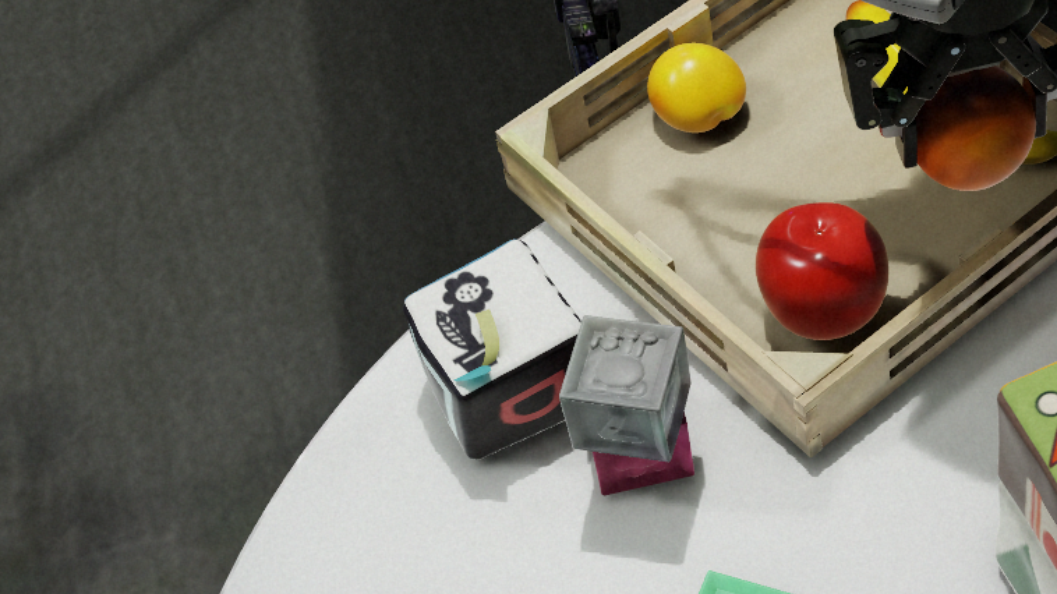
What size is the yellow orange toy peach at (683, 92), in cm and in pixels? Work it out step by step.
True span: about 5.8 cm
Opposite edges: (655, 110), (734, 62)
Span in the image = sqrt((734 - 655)^2 + (110 - 62)^2) = 92 px
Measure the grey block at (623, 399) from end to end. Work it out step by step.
True span: about 7.4 cm
Opposite edges: (616, 454), (634, 320)
Span in the image = sqrt((634 - 616)^2 + (454 - 320)^2) = 135 px
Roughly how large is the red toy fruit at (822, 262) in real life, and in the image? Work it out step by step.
True span: about 7.9 cm
Opposite edges: (822, 202), (822, 340)
Span in the image = 340 - 202 = 138 px
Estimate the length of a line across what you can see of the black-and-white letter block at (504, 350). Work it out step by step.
True span: about 10.5 cm
Opposite edges: (462, 266), (544, 430)
Span in the image = sqrt((544 - 462)^2 + (430 - 266)^2) = 183 px
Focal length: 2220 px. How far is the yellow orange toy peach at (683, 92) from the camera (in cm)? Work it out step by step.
Depth = focal length * true span / span in the image = 2220 * 5.8 / 92 = 140.0 cm
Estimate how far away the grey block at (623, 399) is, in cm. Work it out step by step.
Depth = focal length * true span / span in the image = 2220 * 7.4 / 135 = 121.7 cm
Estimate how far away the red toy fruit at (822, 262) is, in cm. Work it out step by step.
Depth = focal length * true span / span in the image = 2220 * 7.9 / 138 = 127.1 cm
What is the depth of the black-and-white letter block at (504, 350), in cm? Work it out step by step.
Depth = focal length * true span / span in the image = 2220 * 10.5 / 183 = 127.4 cm
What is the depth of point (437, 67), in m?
2.502
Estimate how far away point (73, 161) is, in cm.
246.1
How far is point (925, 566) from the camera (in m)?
1.194
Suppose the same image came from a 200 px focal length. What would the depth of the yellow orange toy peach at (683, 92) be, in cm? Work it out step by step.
Depth = focal length * true span / span in the image = 200 * 5.8 / 92 = 12.6 cm
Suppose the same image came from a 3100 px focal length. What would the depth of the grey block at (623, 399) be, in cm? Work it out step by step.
Depth = focal length * true span / span in the image = 3100 * 7.4 / 135 = 169.9 cm
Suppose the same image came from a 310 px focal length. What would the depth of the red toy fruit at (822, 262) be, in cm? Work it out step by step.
Depth = focal length * true span / span in the image = 310 * 7.9 / 138 = 17.7 cm
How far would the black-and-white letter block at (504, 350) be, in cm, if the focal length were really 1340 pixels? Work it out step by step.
Depth = focal length * true span / span in the image = 1340 * 10.5 / 183 = 76.9 cm
